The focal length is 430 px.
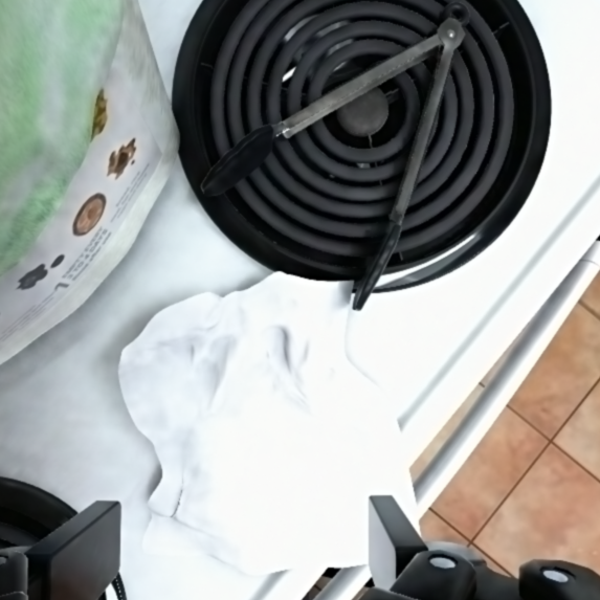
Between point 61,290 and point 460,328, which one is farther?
point 460,328

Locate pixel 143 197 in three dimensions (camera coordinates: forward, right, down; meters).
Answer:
(0.247, -0.089, -0.057)

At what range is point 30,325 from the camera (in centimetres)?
22.8

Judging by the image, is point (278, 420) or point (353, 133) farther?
point (353, 133)

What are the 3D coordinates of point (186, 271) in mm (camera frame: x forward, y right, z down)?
(276, -73, -17)

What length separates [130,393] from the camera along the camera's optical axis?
0.224 meters

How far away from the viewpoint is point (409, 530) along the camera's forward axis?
0.096 metres

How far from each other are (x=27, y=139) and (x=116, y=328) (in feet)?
0.522

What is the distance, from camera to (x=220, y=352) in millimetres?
248

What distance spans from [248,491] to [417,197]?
0.687 ft

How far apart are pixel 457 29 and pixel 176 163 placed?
0.625 feet

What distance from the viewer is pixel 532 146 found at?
284 mm

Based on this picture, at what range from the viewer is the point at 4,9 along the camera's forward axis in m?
0.104

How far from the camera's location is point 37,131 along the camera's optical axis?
0.434 feet

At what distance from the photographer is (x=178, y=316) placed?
0.726 ft

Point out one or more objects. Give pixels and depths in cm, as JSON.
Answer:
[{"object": "utensil", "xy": [246, 153], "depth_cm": 24.9}, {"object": "paper towel", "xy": [270, 372], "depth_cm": 26.1}]

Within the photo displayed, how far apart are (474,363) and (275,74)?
22.1cm

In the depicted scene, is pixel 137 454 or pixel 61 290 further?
pixel 137 454
